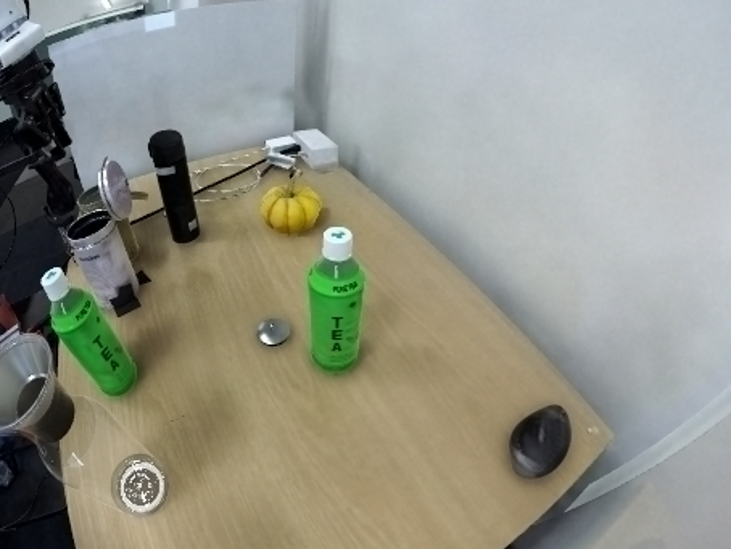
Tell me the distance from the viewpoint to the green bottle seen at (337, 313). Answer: The depth is 40 centimetres.
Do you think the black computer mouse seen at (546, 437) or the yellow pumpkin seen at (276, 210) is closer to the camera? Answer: The nearer one is the black computer mouse.
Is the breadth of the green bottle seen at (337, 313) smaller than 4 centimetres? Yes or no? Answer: No.
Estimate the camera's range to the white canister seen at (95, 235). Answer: It's roughly 43 centimetres from the lens.
